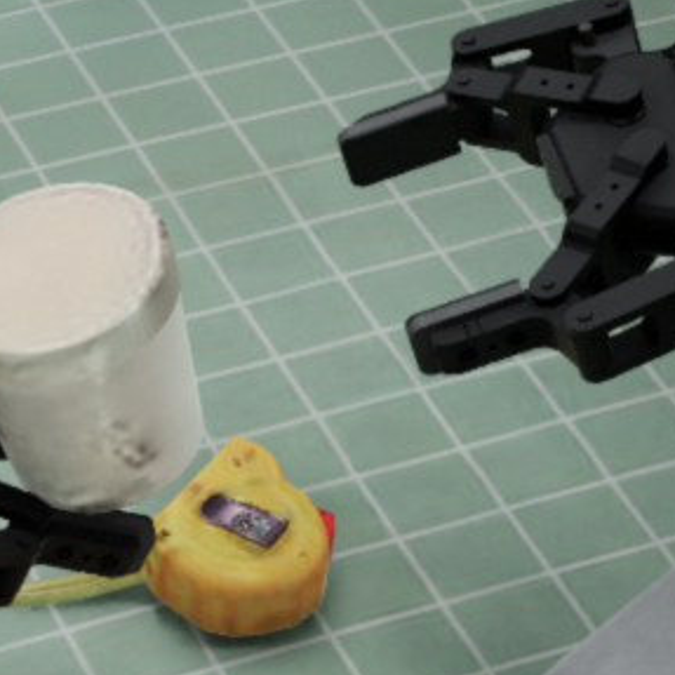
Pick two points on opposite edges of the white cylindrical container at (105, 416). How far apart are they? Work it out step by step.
Real size ≈ 6.5 cm
Endpoints: (5, 453), (197, 384)
Size in pixels = √((197 - 5)² + (453 - 384)²) = 204 px
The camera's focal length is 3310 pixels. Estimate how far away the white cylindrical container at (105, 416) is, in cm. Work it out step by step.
Distance from the camera = focal length · real size / size in pixels = 3310 · 6.5 / 204 = 105.5 cm
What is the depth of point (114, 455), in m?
1.04
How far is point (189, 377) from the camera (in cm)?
105.5
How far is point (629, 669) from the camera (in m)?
0.72
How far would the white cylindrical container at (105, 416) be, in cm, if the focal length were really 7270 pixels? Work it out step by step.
Distance from the camera = focal length · real size / size in pixels = 7270 · 6.5 / 204 = 231.6 cm
